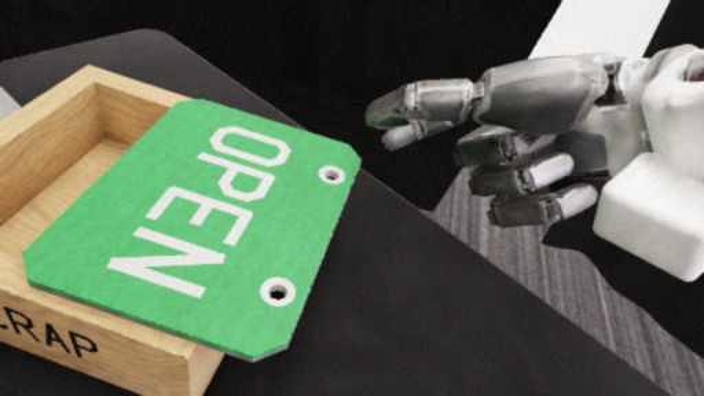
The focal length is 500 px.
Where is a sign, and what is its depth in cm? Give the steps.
Position in the image: (200, 216)
Edges: (93, 182), (321, 260)
Size in pixels = sqrt((321 - 93)**2 + (260 - 182)**2) = 241 px
Actual size ~ 13.2 cm
Depth = focal length * actual size / size in pixels = 500 * 13.2 / 241 = 27.4 cm
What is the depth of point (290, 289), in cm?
24.5
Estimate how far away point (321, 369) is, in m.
0.287
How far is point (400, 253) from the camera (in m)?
0.364
